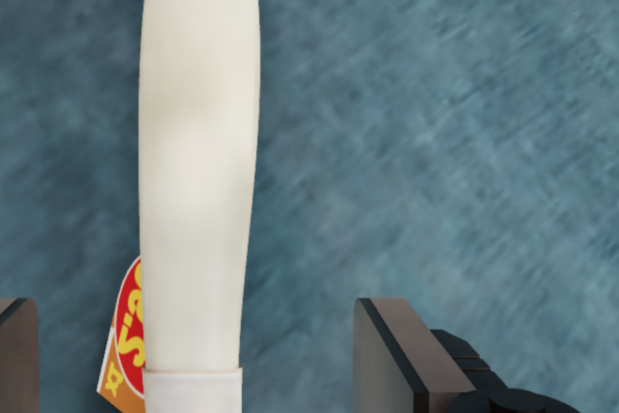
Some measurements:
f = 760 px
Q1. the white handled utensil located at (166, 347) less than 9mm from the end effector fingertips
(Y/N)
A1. N

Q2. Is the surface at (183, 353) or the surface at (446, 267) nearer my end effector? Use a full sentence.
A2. Between the surface at (183, 353) and the surface at (446, 267), the end effector is closest to the surface at (183, 353).

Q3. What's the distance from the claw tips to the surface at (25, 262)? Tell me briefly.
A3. The surface at (25, 262) sits 86mm from the gripper's fingertips.

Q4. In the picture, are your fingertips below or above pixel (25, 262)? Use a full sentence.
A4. The fingertips appear below pixel (25, 262) in the picture.

